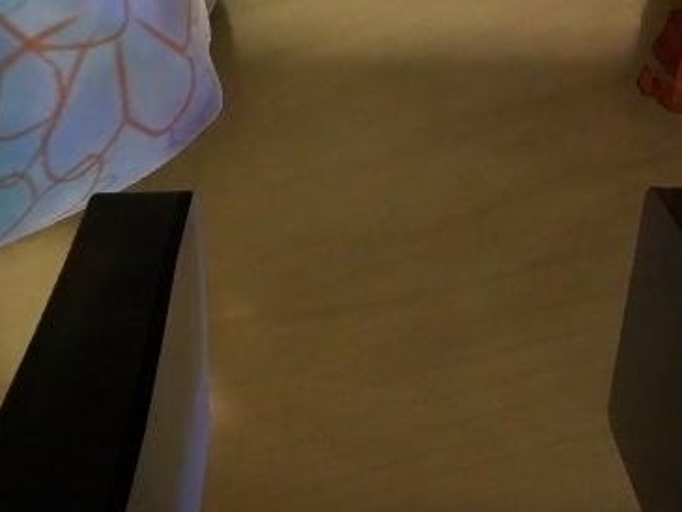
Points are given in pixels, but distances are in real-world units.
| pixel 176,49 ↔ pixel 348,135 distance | 0.078 m |
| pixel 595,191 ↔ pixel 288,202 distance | 0.071 m |
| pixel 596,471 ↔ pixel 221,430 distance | 0.104 m |
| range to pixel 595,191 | 0.233 m |
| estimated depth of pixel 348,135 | 0.224 m |
